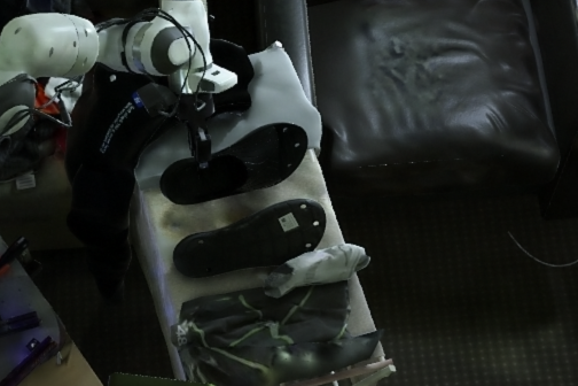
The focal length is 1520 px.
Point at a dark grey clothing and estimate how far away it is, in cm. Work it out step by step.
Position in the image: (259, 337)
Edge pixels: (182, 367), (349, 301)
Size in the image = √((349 - 182)² + (367 - 301)²) = 180 px
Real size ≈ 33.4 cm
Depth = focal length · real size / size in the image = 1520 · 33.4 / 180 = 282.0 cm
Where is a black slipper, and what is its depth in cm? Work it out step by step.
Position in the image: (273, 154)
Edge pixels: (166, 197), (308, 139)
Size in the image = √((308 - 166)² + (197 - 139)²) = 153 px
Real size ≈ 29.9 cm
Depth = focal length · real size / size in the image = 1520 · 29.9 / 153 = 297.0 cm
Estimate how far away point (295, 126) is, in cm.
293.6
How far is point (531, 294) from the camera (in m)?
3.926
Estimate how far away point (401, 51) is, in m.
3.843
